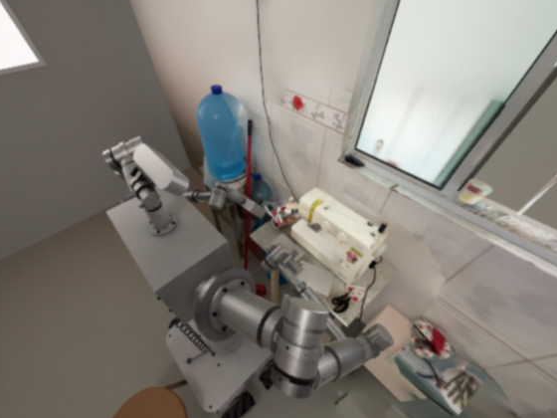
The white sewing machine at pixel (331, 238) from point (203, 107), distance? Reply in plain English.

About 910 mm apart.

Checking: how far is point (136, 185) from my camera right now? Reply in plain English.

Approximately 456 mm.

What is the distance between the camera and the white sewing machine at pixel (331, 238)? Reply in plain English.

Approximately 1109 mm.

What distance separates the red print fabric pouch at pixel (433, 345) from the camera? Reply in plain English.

The red print fabric pouch at pixel (433, 345) sits about 1039 mm away.

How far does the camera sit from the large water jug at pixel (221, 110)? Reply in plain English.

Roughly 1175 mm from the viewpoint.

